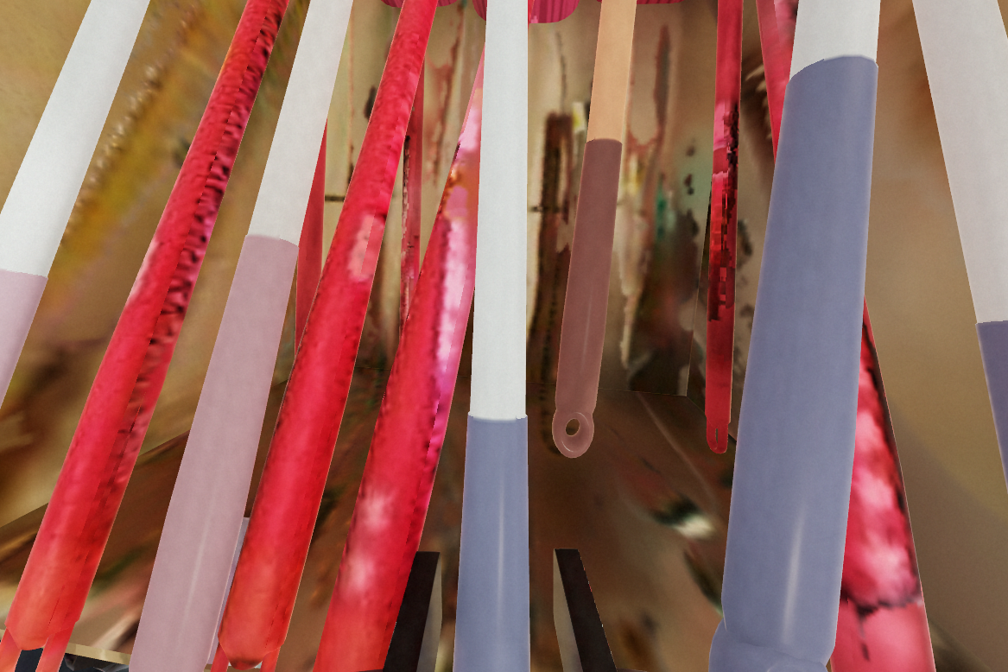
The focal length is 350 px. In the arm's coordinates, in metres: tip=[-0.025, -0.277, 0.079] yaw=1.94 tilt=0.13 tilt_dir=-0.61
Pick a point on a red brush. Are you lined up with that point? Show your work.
Red brush: at (358, 244)
Going straight down, the gripper lands at: (498, 570)
Offset right in the picture ≈ -0.056 m
Offset up in the picture ≈ 0.097 m
Picture right, in the arm's axes = (cos(yaw), sin(yaw)) = (cos(1.94), sin(1.94)) = (-0.361, 0.933)
Picture up, in the arm's axes = (-sin(yaw), cos(yaw)) = (-0.933, -0.361)
Move = offset right * picture right + offset up * picture up = -0.056 * (-0.361, 0.933) + 0.097 * (-0.933, -0.361) = (-0.070, -0.087) m
Target = tip + move = (-0.025, -0.277) + (-0.070, -0.087) = (-0.095, -0.364) m
Length of the move = sqrt((-0.070)^2 + (-0.087)^2) = 0.112 m
Lined up (within 0.02 m)? 0.112 >= 0.02, so no
